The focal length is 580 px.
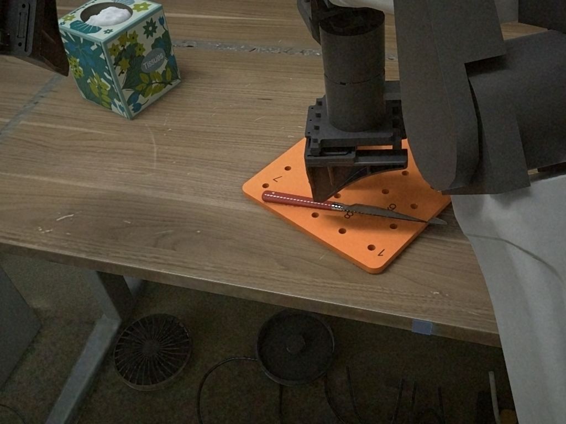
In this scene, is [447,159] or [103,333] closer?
[447,159]

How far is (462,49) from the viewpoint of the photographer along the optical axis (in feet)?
0.78

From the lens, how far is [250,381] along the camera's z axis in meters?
1.47

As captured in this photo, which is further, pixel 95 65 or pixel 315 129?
pixel 95 65

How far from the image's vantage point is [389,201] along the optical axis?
26.18 inches

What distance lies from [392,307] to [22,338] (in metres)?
1.32

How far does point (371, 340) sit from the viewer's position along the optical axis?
4.996 ft

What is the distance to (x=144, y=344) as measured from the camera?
59.11 inches

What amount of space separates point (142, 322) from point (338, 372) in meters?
0.54

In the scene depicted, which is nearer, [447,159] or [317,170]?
[447,159]

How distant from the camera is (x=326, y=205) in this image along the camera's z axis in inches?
25.97

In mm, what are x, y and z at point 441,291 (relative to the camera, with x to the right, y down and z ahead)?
(160, 80, 584)

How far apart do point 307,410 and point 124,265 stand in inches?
35.33

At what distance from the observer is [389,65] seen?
0.88 m

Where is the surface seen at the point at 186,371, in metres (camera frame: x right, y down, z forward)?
(-0.251, 0.415, 1.512)

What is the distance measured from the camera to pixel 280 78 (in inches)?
34.73

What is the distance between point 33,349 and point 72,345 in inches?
4.28
